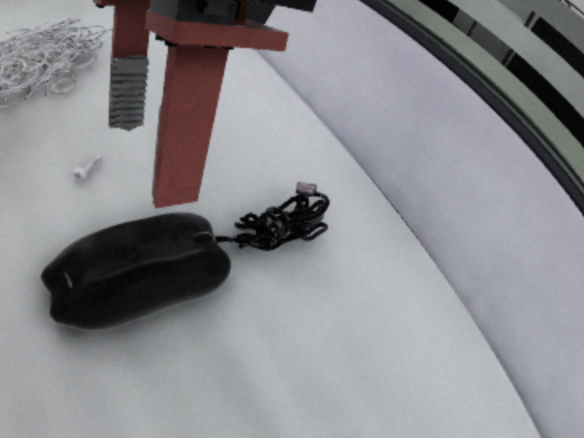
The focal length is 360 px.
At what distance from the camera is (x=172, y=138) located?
0.118 m

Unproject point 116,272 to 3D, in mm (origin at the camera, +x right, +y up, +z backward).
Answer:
(-90, -30, -171)

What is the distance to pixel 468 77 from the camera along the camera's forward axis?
0.224 metres

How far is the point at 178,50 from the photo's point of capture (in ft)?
0.320

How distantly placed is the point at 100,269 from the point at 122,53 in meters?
0.116

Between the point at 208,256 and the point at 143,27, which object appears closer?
the point at 143,27

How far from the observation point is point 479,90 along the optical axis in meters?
0.221

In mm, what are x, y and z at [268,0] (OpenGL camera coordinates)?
(-4, 56, -81)

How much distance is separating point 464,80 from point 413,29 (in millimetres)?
57

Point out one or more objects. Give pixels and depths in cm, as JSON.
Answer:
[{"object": "black computer mouse", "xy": [106, 267], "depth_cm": 17.1}]

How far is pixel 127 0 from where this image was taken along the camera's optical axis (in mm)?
141

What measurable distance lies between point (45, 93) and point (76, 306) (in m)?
0.222

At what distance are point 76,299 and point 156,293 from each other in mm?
44

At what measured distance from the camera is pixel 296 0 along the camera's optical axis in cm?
8.6

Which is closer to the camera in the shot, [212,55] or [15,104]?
[212,55]

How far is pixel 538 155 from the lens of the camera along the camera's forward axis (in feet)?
0.664

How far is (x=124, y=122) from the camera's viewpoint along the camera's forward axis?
17.9 cm

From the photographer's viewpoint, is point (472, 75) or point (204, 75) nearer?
point (204, 75)
